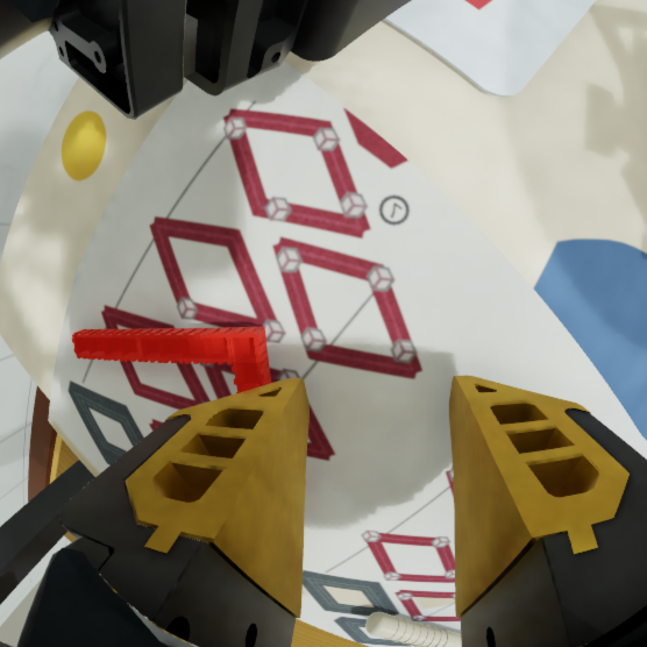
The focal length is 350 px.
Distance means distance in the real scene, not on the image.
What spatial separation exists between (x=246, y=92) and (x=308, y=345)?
77 millimetres

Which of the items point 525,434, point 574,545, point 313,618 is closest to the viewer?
point 574,545

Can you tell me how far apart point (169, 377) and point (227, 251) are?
0.155 feet

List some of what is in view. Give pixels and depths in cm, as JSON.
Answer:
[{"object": "small white plastic mallet", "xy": [420, 639], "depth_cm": 11.4}]

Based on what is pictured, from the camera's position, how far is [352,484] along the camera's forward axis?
0.360 ft

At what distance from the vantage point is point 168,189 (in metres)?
0.096

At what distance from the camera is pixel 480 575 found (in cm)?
4.9

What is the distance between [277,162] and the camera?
9.0 cm

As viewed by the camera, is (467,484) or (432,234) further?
(432,234)

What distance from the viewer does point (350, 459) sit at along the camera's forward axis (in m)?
0.107

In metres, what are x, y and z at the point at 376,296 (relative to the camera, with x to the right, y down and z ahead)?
(0.014, -0.007, 0.094)

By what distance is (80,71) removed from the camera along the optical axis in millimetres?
43

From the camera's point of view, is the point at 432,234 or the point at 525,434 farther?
the point at 432,234

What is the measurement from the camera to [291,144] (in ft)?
0.289

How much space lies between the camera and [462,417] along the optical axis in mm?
77

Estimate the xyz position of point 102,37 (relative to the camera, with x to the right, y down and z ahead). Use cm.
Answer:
(-3.5, -4.1, 3.3)

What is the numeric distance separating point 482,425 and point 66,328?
142 mm

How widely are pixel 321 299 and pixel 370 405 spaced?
34 mm
